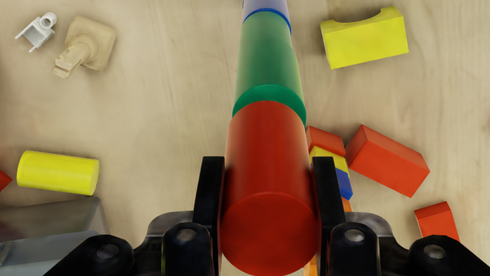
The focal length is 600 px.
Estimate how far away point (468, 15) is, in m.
0.472
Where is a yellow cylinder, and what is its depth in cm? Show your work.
Pixel: (68, 175)
Endpoints: (18, 167), (97, 178)
Size in pixels = √((97 − 18)² + (178 − 167)²) = 80 px
Physical size ≈ 6.4 cm
Distance from the camera = focal length × physical size ÷ size in pixels = 600 × 6.4 ÷ 80 = 48.0 cm
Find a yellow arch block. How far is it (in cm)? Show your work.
Pixel: (352, 49)
Endpoints: (324, 45), (405, 28)
Size in pixels = √((405 − 324)² + (45 − 28)²) = 83 px
Physical size ≈ 6.0 cm
Distance from the camera = focal length × physical size ÷ size in pixels = 600 × 6.0 ÷ 83 = 43.4 cm
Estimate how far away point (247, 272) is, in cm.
17.4
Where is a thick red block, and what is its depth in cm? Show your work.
Pixel: (372, 156)
Endpoints: (349, 142), (423, 180)
Size in pixels = √((423 − 349)² + (180 − 142)²) = 83 px
Physical size ≈ 6.6 cm
Distance from the camera = focal length × physical size ÷ size in pixels = 600 × 6.6 ÷ 83 = 47.7 cm
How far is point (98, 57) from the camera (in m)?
0.466
